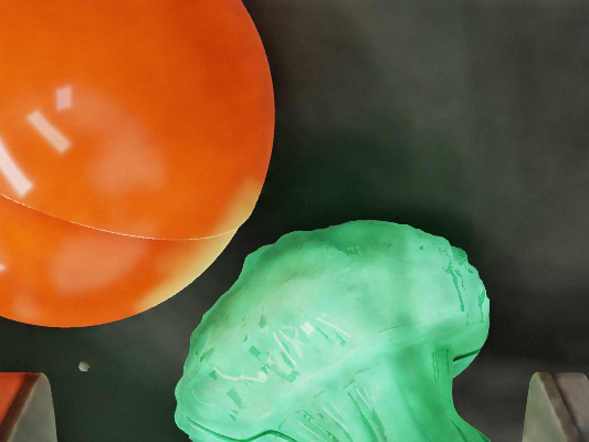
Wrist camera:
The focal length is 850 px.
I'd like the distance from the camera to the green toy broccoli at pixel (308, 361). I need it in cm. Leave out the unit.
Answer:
12.6
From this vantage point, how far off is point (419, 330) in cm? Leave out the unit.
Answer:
13.1
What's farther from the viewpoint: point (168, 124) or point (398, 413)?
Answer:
point (398, 413)
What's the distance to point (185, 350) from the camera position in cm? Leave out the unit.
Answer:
18.0
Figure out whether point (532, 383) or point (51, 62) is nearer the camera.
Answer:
point (51, 62)
